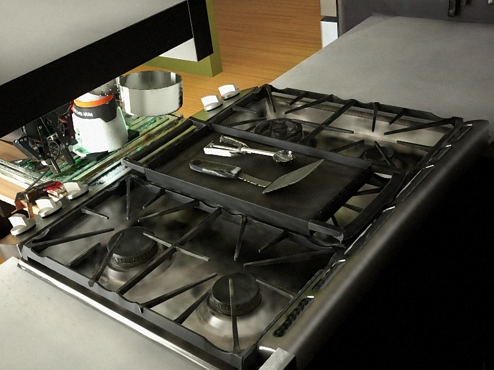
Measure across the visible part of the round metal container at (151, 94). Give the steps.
Physical size ≈ 7.1 cm
Edges: (118, 94), (182, 94)
Size in the image = 182 - 118 = 64 px
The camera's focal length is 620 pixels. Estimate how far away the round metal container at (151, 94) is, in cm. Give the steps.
Distance = focal length * physical size / size in the image = 620 * 7.1 / 64 = 68.8 cm
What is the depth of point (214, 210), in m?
1.154
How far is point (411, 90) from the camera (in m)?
1.529
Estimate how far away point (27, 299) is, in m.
1.071
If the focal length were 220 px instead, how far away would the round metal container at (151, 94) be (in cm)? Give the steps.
Distance = focal length * physical size / size in the image = 220 * 7.1 / 64 = 24.4 cm
